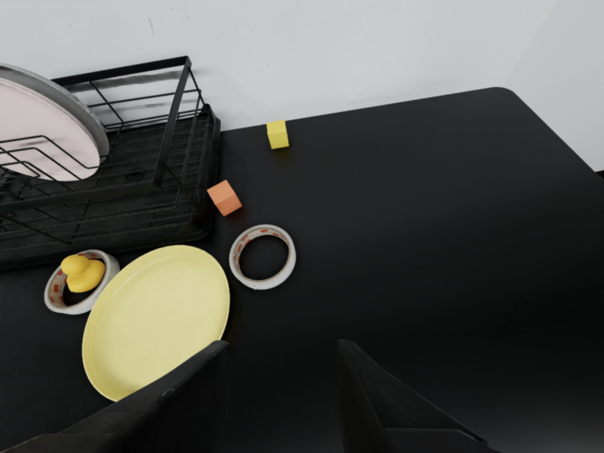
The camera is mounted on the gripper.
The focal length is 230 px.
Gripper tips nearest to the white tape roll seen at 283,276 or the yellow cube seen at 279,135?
The white tape roll
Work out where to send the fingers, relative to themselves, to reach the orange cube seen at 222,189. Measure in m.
Left by 0.116 meters; up by 0.097 meters; forward by 0.280 meters
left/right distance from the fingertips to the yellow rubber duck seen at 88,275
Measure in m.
Left by 0.293 meters
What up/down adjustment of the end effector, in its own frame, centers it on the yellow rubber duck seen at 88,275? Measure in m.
Down by 0.029 meters
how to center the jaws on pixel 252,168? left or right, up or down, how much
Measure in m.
Left by 0.083 meters; up by 0.145 meters
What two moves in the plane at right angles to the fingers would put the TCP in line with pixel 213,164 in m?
Left by 0.154 meters; up by 0.151 meters
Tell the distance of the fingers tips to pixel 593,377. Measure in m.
About 0.358 meters
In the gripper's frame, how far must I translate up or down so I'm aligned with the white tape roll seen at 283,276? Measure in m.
Down by 0.024 meters
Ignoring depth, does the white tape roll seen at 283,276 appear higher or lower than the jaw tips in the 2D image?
Higher
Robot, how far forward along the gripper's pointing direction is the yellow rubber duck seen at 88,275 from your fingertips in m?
About 0.241 meters
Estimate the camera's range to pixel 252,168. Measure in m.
About 0.423 meters
